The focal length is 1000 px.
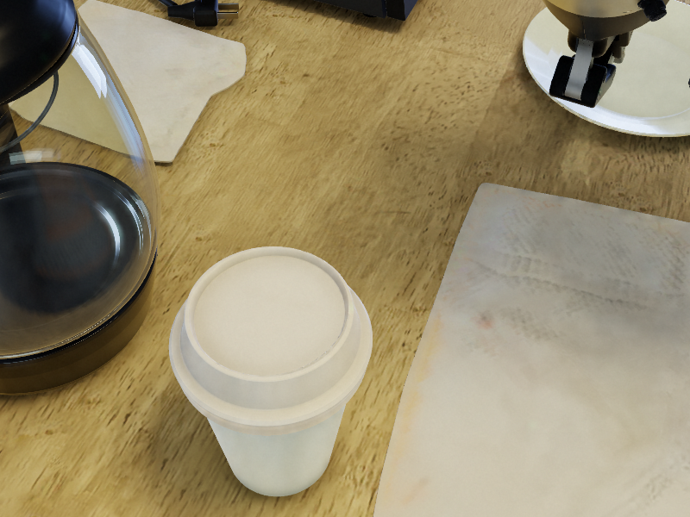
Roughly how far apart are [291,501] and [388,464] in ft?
0.177

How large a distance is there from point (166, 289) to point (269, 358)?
191 mm

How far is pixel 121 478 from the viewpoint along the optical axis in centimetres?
52.8

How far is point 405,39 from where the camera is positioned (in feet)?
2.525

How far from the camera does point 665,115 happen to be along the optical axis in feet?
2.319

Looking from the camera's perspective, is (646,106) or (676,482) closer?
(676,482)

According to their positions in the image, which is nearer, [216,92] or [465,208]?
[465,208]

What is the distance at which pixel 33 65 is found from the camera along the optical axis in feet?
1.396

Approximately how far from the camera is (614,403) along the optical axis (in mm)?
555

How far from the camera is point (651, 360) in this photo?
0.574 metres

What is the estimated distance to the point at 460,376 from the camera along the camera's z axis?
56.8 cm

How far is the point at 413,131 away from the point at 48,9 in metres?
0.319

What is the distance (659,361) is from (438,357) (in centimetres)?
12.7

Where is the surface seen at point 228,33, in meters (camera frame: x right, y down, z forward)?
(-0.090, -0.175, 0.771)

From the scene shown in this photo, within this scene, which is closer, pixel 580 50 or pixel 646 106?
pixel 580 50

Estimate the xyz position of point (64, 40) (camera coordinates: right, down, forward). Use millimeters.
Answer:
(-123, -96, 440)

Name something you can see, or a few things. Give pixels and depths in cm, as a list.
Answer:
- lidded coffee cup [301,331]: 44.2 cm
- black power cord [202,5]: 76.5 cm

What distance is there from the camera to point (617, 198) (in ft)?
2.168
